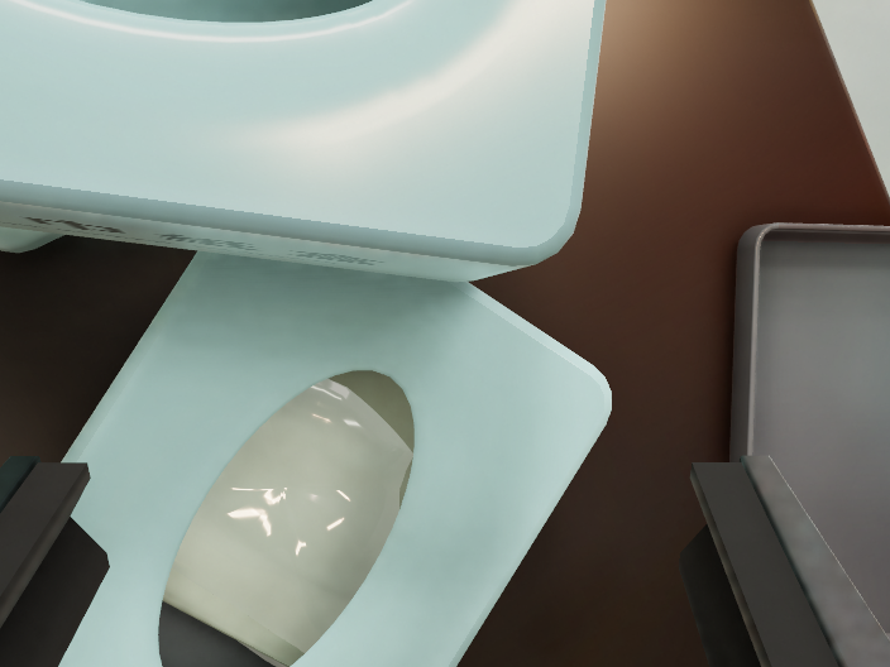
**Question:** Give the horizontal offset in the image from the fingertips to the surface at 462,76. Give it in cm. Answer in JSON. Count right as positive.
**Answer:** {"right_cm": 1.1}

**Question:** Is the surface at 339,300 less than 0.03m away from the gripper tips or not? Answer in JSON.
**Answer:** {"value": false}

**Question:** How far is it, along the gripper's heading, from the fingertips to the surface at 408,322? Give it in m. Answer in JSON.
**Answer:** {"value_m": 0.068}

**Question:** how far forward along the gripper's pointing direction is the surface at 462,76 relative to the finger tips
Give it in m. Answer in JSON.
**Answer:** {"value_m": 0.021}

